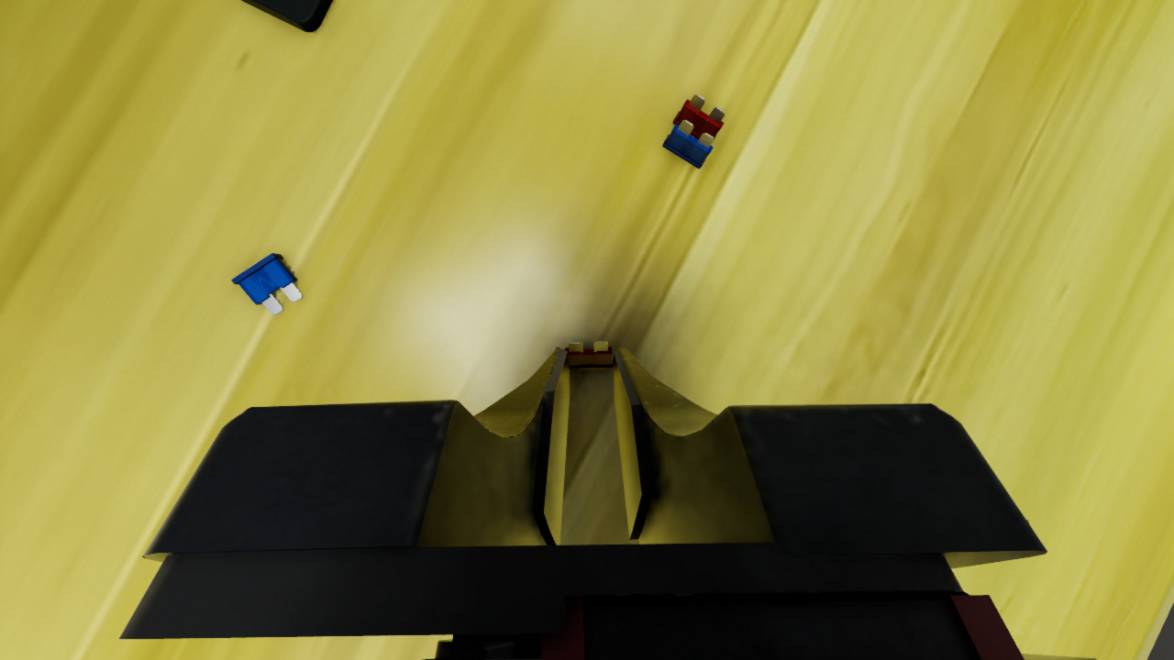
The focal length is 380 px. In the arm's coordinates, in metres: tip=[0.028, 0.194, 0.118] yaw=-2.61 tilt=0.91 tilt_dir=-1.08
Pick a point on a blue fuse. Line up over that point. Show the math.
Blue fuse: at (269, 278)
Spot straight below the gripper: (586, 344)
Offset right in the image ≈ -0.128 m
Offset up in the image ≈ 0.028 m
Image right, in the arm's axes = (cos(yaw), sin(yaw)) = (cos(-2.61), sin(-2.61)) = (-0.862, -0.507)
Image up, in the arm's axes = (-sin(yaw), cos(yaw)) = (0.507, -0.862)
Move = offset right × image right + offset up × image up = -0.128 × (-0.862, -0.507) + 0.028 × (0.507, -0.862) = (0.125, 0.041) m
Target = tip + move = (0.028, 0.194) + (0.125, 0.041) = (0.153, 0.235) m
Distance to move = √(0.125² + 0.041²) = 0.132 m
Lined up before the move (within 0.02 m)? 0.132 ≥ 0.02, so no
